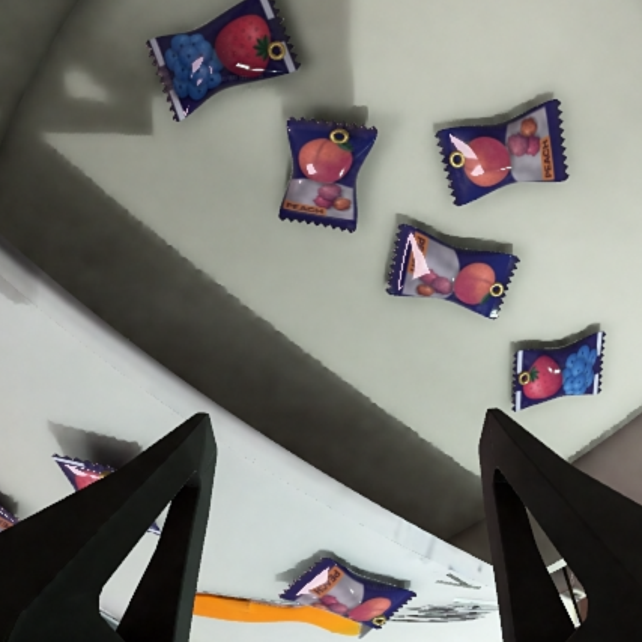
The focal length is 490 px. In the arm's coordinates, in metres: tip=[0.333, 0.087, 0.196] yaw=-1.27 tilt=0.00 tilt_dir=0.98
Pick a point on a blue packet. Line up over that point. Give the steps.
Blue packet: at (352, 599)
Where the gripper would land: (355, 241)
Error right in the image ~ 0.001 m
Error up in the image ~ -0.131 m
Image right, in the arm's axes = (cos(yaw), sin(yaw)) = (cos(-1.27), sin(-1.27)) = (0.296, -0.955)
Image up, in the arm's axes = (-sin(yaw), cos(yaw)) = (0.955, 0.296)
Move = error right * image right + error up * image up = 0.001 * (0.296, -0.955) + (-0.131) * (0.955, 0.296) = (-0.125, -0.040) m
Goal = tip + move = (0.333, 0.087) + (-0.125, -0.040) = (0.208, 0.047) m
Length of the move = sqrt((-0.125)**2 + (-0.040)**2) = 0.131 m
Lined up to begin with (within 0.02 m)? 0.131 >= 0.02, so no
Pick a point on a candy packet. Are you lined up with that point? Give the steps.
Candy packet: at (319, 145)
Where the gripper would land: (355, 241)
Error right in the image ~ -0.015 m
Error up in the image ~ 0.047 m
Image right, in the arm's axes = (cos(yaw), sin(yaw)) = (cos(-1.27), sin(-1.27)) = (0.296, -0.955)
Image up, in the arm's axes = (-sin(yaw), cos(yaw)) = (0.955, 0.296)
Move = error right * image right + error up * image up = -0.015 * (0.296, -0.955) + 0.047 * (0.955, 0.296) = (0.040, 0.028) m
Goal = tip + move = (0.333, 0.087) + (0.040, 0.028) = (0.373, 0.115) m
Length of the move = sqrt(0.040**2 + 0.028**2) = 0.049 m
Lined up (within 0.02 m)? 0.049 >= 0.02, so no
